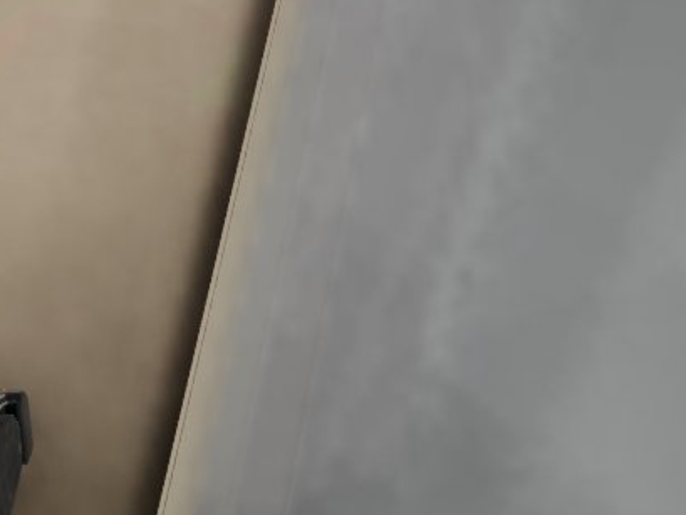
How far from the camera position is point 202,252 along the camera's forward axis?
14.9 cm

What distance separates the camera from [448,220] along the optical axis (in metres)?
0.136

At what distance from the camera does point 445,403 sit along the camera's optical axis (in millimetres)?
129

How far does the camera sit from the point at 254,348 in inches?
5.05

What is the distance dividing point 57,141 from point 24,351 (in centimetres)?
2.2

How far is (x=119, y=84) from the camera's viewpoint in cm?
15.3

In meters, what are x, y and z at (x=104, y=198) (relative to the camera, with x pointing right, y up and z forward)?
(-0.024, 0.006, 0.148)

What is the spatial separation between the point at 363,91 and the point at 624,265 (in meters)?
0.030

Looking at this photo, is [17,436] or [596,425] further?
[596,425]

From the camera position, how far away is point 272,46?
0.145 meters

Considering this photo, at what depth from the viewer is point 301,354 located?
0.420 ft

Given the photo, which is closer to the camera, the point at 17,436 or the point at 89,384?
the point at 17,436

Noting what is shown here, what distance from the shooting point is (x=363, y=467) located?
12.5 cm

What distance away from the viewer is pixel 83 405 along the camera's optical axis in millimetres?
140

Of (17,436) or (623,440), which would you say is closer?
(17,436)

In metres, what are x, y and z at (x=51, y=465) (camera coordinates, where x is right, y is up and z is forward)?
(-0.027, -0.019, 0.137)

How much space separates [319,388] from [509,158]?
0.030 metres

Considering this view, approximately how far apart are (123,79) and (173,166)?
1.1cm

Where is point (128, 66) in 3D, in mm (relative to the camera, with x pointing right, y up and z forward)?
(-22, 20, 154)

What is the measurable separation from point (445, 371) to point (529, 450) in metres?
0.010
